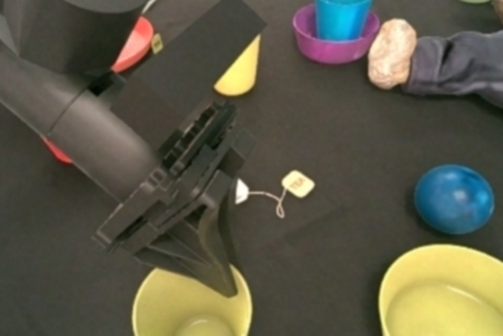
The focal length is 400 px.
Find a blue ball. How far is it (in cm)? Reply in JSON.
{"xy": [455, 205], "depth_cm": 34.0}
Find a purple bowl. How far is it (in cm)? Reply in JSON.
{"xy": [337, 50], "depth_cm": 55.2}
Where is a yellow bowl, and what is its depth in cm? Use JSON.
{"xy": [450, 330], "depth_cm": 31.6}
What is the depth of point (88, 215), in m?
0.431
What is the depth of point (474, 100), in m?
0.505
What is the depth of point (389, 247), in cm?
37.4
